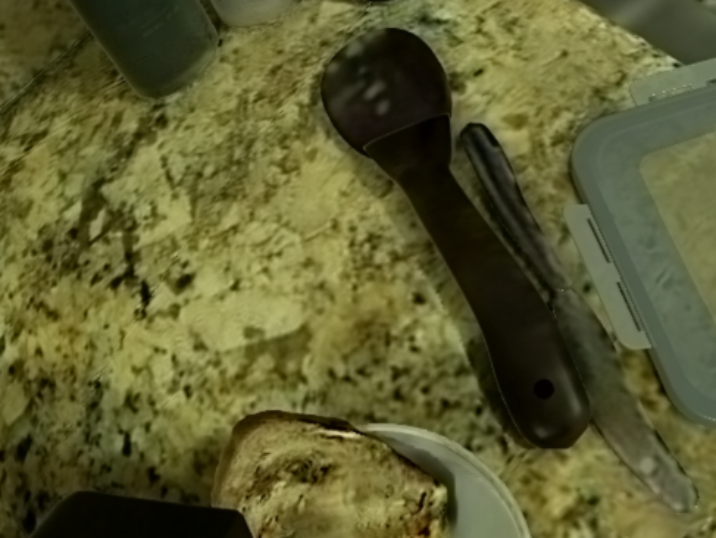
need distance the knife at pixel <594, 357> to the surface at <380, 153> The direct distance between the knife at pixel <594, 357> and the surface at <380, 153> works out to 14.5 centimetres.
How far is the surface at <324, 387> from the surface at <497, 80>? The direct distance between the surface at <324, 387> and the surface at <497, 80> works out to 19.7 centimetres.
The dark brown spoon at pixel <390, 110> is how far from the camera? The dark brown spoon at pixel <390, 110> lies at roughly 36.4 centimetres from the camera.
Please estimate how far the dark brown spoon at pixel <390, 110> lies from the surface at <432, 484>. In the real scene, the dark brown spoon at pixel <390, 110> and the surface at <432, 484> are separated by 21.4 centimetres, point to point.
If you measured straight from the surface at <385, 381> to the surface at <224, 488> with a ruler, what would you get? Measured point to point, the surface at <385, 381> and the surface at <224, 488> are 11.2 centimetres apart.
